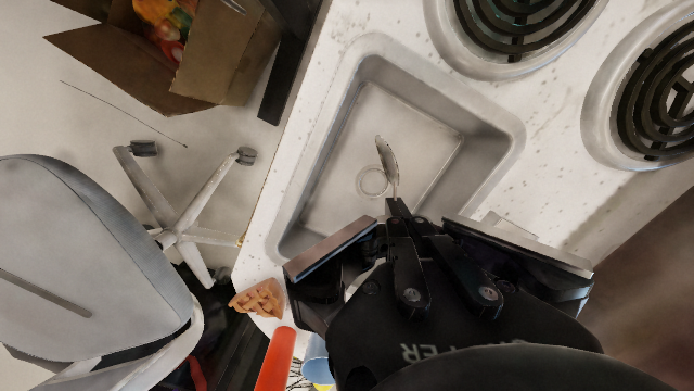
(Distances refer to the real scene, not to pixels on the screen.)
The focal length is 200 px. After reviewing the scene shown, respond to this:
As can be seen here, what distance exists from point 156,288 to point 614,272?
0.704 m

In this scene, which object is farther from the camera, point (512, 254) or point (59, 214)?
point (59, 214)

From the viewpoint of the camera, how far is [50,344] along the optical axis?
47.7 cm

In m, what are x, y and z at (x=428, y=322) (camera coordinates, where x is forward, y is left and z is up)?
(0.066, -0.027, -0.041)

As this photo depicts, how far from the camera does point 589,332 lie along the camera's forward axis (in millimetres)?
61

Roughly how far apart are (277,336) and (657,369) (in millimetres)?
379

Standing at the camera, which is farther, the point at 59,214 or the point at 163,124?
the point at 163,124

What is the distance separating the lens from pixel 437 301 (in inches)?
2.86

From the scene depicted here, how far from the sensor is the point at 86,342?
47.5cm

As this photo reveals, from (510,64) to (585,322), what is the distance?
0.960 feet

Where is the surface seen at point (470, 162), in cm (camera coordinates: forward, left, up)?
(22.8, -13.9, 3.7)

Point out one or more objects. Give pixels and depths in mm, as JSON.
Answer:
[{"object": "chair", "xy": [38, 211], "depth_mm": 336}, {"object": "red sauce bottle", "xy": [283, 353], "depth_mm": 247}, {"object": "brown pie slice", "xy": [252, 301], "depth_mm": 242}]

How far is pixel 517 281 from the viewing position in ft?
0.289

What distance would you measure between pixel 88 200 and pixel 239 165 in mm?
450

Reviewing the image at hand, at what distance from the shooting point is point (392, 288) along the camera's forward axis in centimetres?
7.9

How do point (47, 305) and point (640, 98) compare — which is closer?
point (640, 98)

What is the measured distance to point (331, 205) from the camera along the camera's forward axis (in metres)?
0.289

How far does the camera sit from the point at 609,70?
159 millimetres
